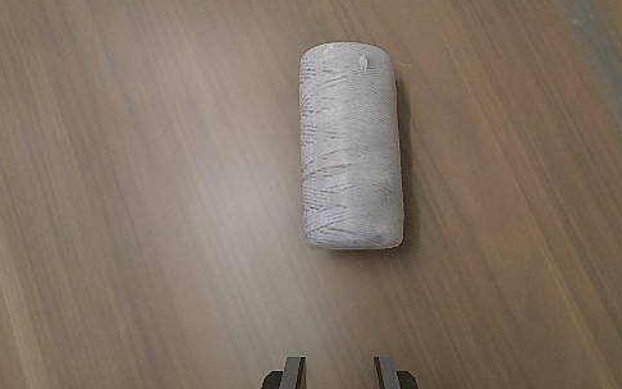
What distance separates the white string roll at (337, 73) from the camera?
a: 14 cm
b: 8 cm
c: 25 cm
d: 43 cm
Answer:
c
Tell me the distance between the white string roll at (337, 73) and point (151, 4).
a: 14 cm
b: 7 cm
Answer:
a
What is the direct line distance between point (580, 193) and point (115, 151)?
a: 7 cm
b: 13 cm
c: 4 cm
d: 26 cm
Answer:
d
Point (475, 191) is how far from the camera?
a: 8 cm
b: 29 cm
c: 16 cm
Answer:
b
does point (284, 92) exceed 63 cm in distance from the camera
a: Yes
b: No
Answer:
b
